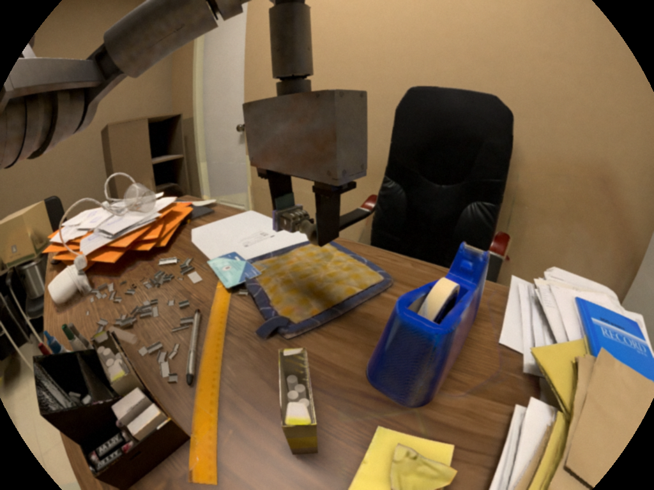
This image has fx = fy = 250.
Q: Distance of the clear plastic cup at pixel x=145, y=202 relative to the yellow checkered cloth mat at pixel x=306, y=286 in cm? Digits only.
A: 45.6
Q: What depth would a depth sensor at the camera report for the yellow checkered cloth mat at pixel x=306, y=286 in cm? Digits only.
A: 36.4
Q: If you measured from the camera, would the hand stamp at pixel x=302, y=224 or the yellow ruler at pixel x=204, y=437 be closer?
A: yellow ruler
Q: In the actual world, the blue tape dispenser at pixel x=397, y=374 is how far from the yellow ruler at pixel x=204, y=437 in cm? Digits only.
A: 19.0
